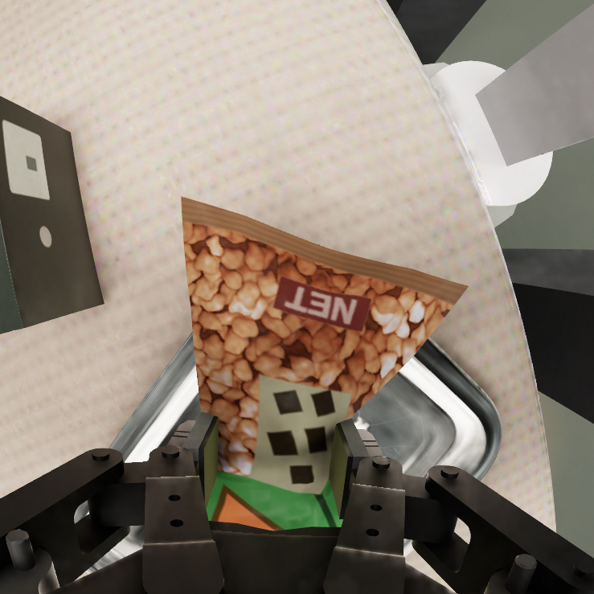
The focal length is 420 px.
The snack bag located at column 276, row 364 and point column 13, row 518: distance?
approx 8.5cm
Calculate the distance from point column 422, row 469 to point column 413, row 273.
I get 14.6cm.
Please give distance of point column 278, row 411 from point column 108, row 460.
Just about 5.4cm.
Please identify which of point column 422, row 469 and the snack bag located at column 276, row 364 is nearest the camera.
The nearer one is the snack bag located at column 276, row 364.
